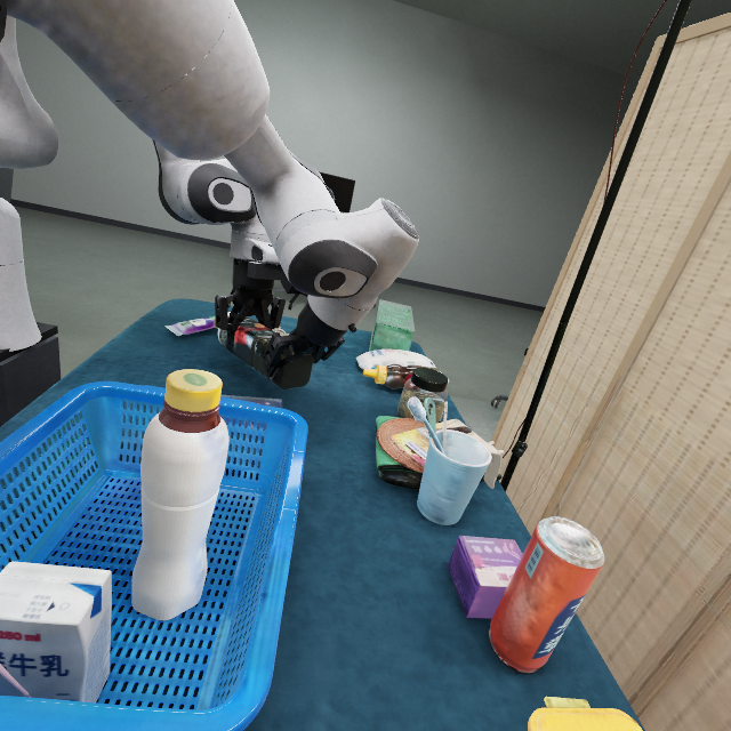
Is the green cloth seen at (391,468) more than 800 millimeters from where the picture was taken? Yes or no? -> No
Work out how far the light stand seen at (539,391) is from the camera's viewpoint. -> About 1044 millimeters
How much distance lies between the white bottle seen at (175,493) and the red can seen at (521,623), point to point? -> About 318 millimeters
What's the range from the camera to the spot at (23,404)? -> About 745 millimeters
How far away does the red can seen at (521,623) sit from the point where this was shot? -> About 378 millimeters
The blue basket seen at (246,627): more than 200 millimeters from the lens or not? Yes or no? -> Yes
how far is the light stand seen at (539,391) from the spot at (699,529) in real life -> About 436 millimeters
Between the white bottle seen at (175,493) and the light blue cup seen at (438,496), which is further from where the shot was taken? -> The light blue cup
